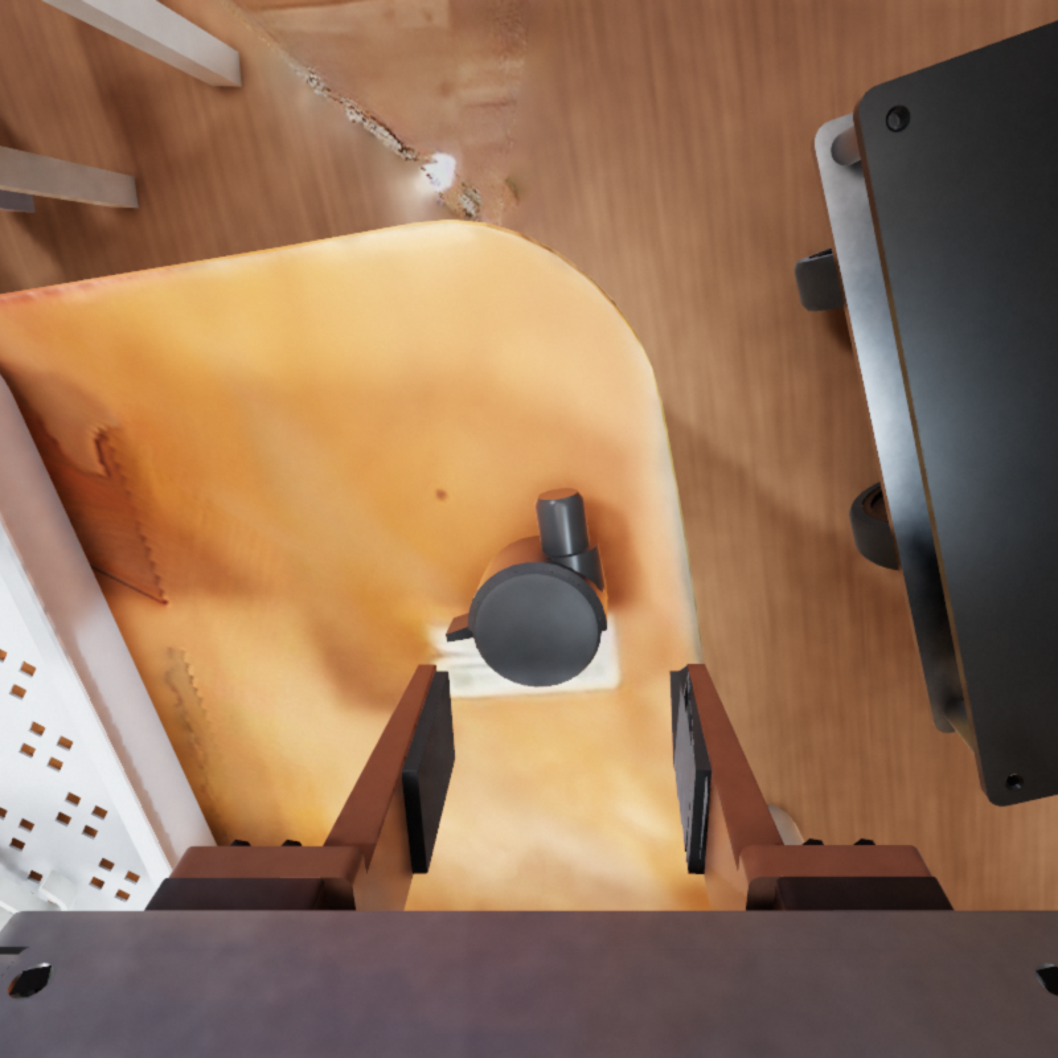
<question>How far does the camera sit from the dark grey caster wheel at (560, 583)? Give it in inches. No need to be exact. Leave out the unit.</question>
<answer>8</answer>
